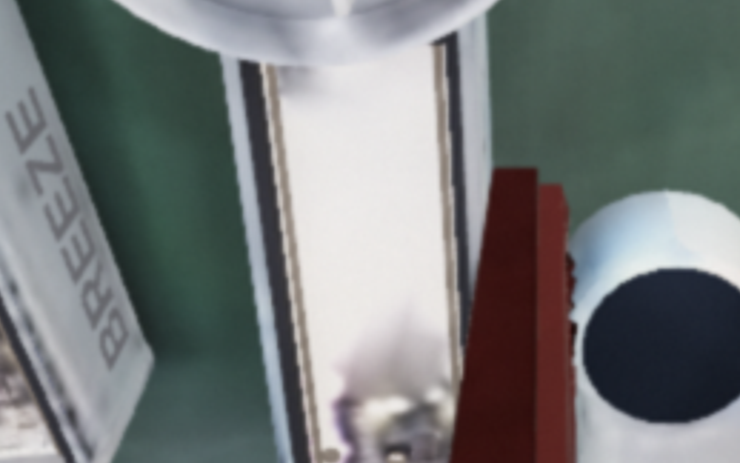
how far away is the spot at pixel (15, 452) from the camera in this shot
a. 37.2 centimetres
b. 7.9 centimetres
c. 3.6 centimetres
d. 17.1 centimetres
d
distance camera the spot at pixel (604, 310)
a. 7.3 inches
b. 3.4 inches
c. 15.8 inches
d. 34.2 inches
b
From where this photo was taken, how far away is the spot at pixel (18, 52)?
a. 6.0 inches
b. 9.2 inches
a
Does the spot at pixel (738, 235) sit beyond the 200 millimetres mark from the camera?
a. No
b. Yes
a
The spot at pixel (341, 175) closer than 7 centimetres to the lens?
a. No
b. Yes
a
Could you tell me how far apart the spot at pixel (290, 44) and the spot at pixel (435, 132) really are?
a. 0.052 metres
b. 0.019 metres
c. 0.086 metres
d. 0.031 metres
d
